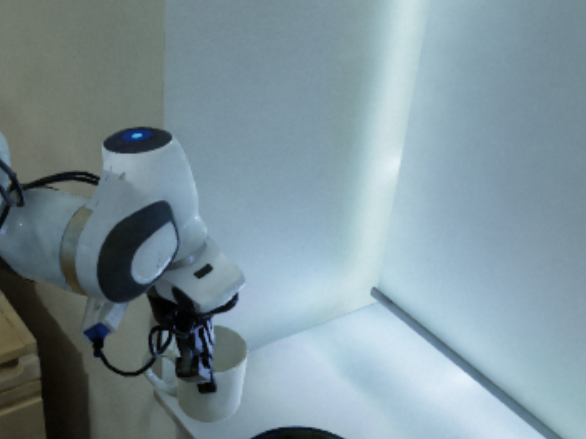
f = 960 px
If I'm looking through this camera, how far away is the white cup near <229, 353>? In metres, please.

1.22 m

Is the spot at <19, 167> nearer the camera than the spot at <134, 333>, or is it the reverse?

the spot at <134, 333>

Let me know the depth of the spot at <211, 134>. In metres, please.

1.18 m

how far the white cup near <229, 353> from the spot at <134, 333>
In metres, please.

0.22 m

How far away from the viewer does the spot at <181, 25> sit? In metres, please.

1.07 m

